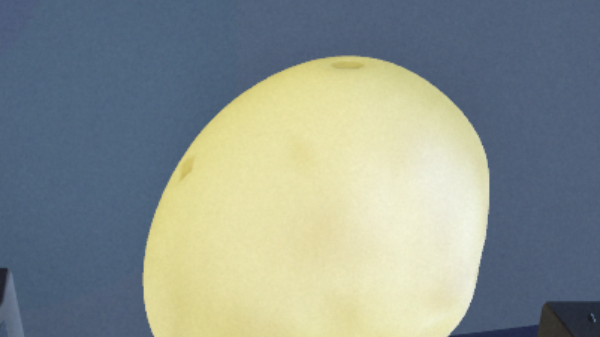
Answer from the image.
### which of the yellow toy potato at (255,259) and the spot at (102,169) does the camera see from farther away
spot at (102,169)

### From where this photo was taken, how far away is the spot at (274,208), in centimeters? Just the number.
8.7

### Looking at this photo, what's the depth of the spot at (331,280), in centimeters? Just the number.
8.6

### How far back from the lens is the spot at (377,51), in centimeters? Just the number.
11.1

### Is the spot at (530,214) nearer the camera than the spot at (332,255) is?
No.

